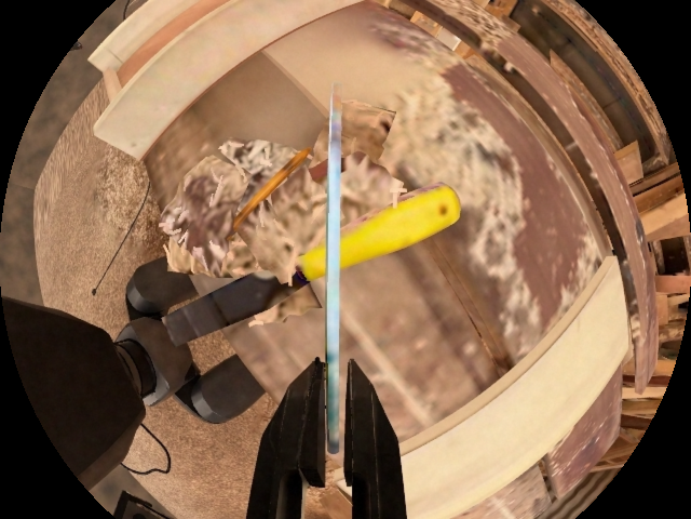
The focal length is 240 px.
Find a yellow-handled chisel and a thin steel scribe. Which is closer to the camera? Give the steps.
Yellow-handled chisel: pixel (267, 289), depth: about 16.3 cm
Thin steel scribe: pixel (336, 120), depth: about 10.7 cm
Comparison: 10.7 < 16.3
Closer: thin steel scribe
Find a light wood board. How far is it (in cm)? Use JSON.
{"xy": [469, 451], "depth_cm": 15.0}
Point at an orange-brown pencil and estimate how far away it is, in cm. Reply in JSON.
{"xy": [298, 157], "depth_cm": 16.7}
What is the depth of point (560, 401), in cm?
14.9
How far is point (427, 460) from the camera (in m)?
0.150
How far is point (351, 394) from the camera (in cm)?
6.9
